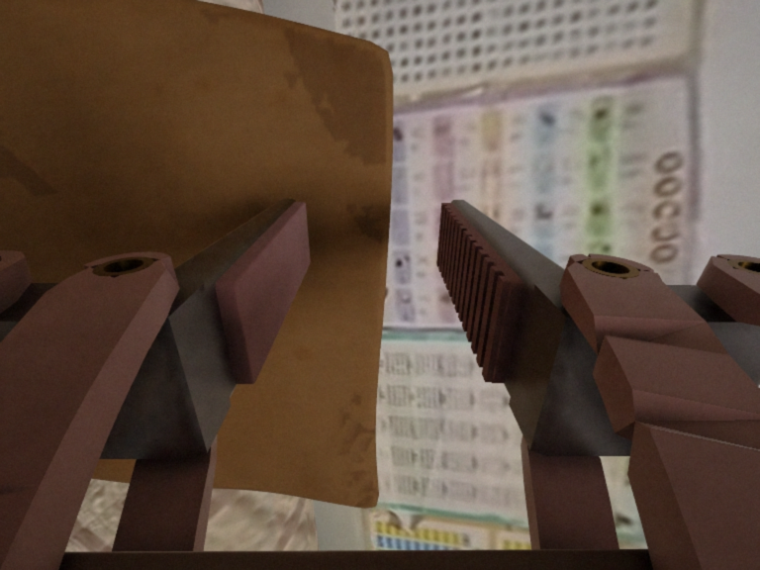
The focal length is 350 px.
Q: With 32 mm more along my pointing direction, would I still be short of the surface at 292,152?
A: Nope
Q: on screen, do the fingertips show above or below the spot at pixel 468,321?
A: Above
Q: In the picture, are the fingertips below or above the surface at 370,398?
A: Above
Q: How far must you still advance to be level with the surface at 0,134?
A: 29 mm
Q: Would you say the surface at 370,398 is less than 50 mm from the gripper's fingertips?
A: Nope
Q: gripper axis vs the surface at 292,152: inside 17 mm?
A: Nope
